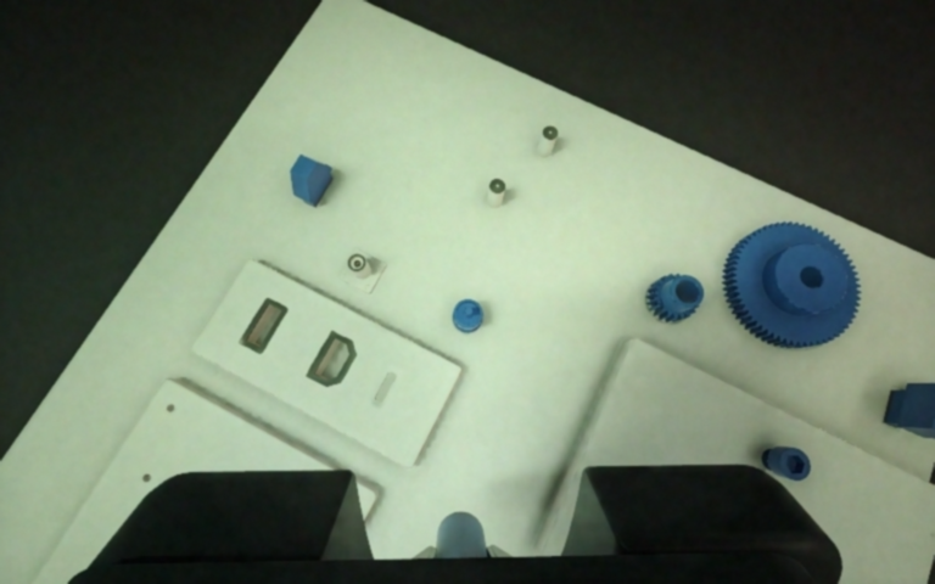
Q: In which direction and by how much should the end effector translate sideways to align with the small blue fastener?
Options: left 14.0 centimeters | right 14.0 centimeters
A: right 14.0 centimeters
Q: Would the small blue gear remain out ahead of the end effector after it moves 6.9 centimeters forward?
Options: No | Yes
A: Yes
Q: The small blue connector at pixel column 306, row 179 vs the small round blue connector at pixel column 466, row 319, closer to tool tip?
Options: the small round blue connector | the small blue connector
A: the small round blue connector
